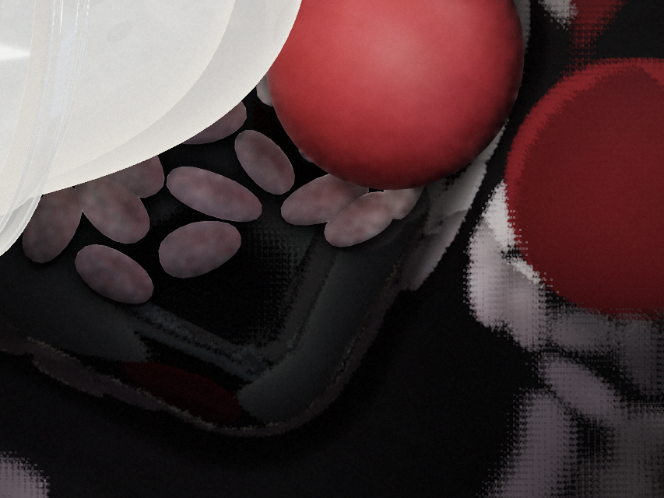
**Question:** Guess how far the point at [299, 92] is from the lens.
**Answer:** About 16.4 cm from the camera.

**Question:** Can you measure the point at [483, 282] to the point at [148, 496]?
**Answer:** roughly 5.5 cm

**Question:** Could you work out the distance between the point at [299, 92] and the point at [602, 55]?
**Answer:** approx 4.5 cm

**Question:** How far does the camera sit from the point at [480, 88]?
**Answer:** Roughly 15.8 cm.

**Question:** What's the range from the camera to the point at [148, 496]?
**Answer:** The camera is 13.6 cm from the point at [148, 496].

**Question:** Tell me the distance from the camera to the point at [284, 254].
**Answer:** The depth is 19.8 cm.

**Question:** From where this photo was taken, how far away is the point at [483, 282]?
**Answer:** It's 15.2 cm away.

